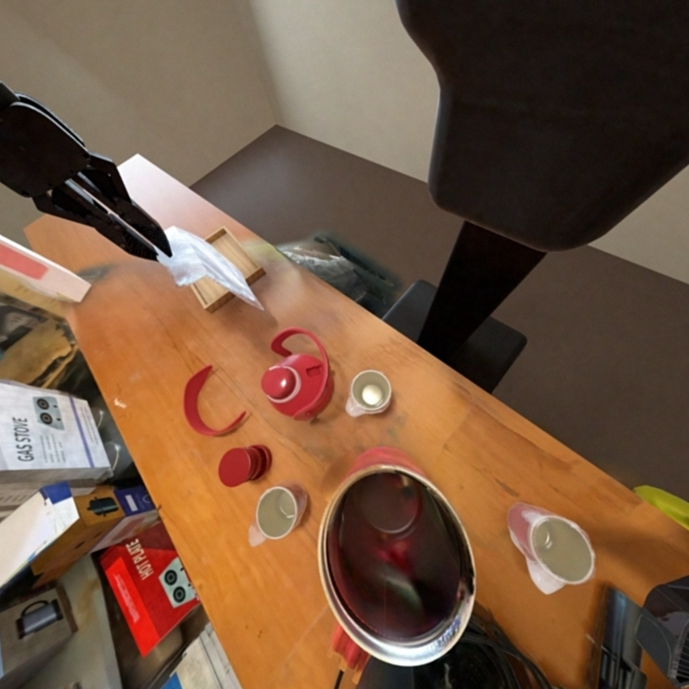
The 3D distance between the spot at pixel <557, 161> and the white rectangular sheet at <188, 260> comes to 42.8 cm.
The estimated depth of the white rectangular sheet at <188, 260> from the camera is 32.7 cm.
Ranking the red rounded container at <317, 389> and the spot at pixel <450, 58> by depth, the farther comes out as the red rounded container at <317, 389>.
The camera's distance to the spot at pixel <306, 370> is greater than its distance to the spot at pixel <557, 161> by 25.9 cm.
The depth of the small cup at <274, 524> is 33.8 cm.
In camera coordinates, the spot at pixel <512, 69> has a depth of 12.9 cm.
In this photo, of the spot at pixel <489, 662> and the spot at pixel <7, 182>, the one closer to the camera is the spot at pixel <7, 182>.
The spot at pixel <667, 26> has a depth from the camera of 8.9 cm.
